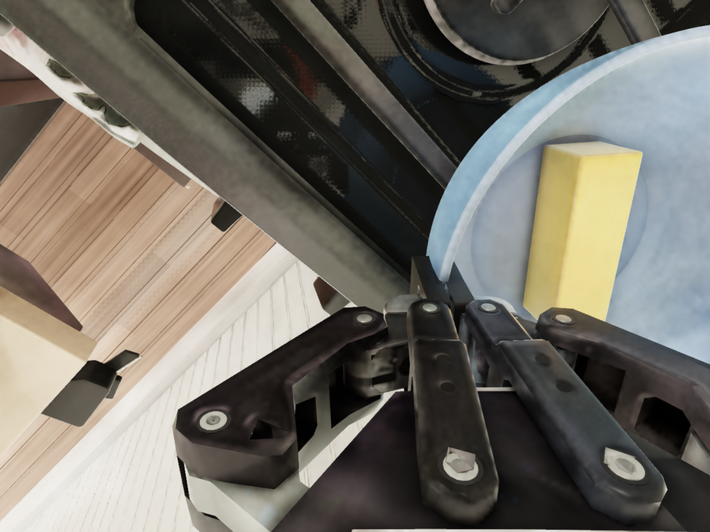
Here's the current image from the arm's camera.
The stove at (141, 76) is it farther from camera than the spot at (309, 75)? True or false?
false
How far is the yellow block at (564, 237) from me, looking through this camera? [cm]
19.1
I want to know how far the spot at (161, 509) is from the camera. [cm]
74.4
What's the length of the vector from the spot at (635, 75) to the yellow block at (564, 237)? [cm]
6.7
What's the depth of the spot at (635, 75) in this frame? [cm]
17.5
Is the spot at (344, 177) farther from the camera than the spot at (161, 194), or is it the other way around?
spot at (161, 194)
